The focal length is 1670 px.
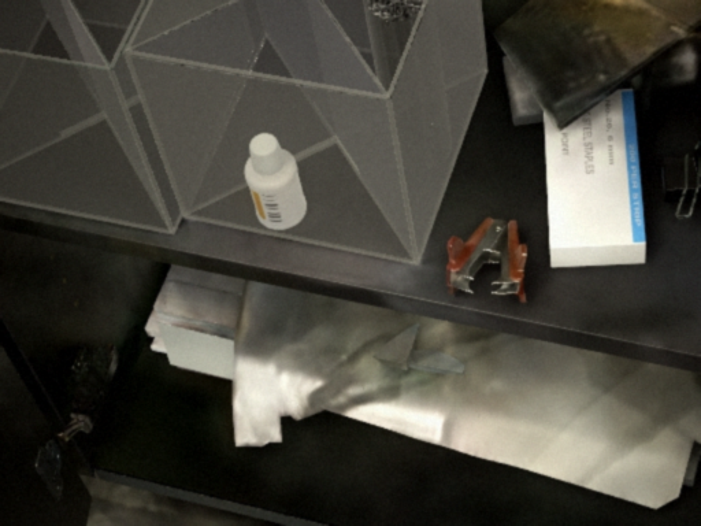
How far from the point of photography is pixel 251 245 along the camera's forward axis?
3.265ft

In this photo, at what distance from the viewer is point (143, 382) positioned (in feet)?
4.495

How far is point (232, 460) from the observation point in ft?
4.329

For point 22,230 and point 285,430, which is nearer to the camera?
point 22,230

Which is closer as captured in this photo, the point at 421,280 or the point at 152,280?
the point at 421,280

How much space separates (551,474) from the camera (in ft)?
4.119

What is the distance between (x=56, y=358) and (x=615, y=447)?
1.384ft

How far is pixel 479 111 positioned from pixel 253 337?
343 millimetres

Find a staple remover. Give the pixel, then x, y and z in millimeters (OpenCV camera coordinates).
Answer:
(471, 254), at (69, -5, 945)

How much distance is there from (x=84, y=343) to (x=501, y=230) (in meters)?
0.442

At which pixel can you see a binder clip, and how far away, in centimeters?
(678, 177), 96.5 centimeters

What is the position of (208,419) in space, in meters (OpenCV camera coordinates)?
(-0.114, 0.126, 1.343)

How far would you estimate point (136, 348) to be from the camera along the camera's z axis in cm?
138.4

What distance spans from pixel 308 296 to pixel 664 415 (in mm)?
287

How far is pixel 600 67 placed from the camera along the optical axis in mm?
978

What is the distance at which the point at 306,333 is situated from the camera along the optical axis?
1.286 metres

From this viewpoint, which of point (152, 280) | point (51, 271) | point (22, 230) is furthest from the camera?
point (152, 280)

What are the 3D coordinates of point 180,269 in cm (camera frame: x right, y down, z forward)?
(-13.7, 0.5, 134.0)

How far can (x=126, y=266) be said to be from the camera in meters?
1.332
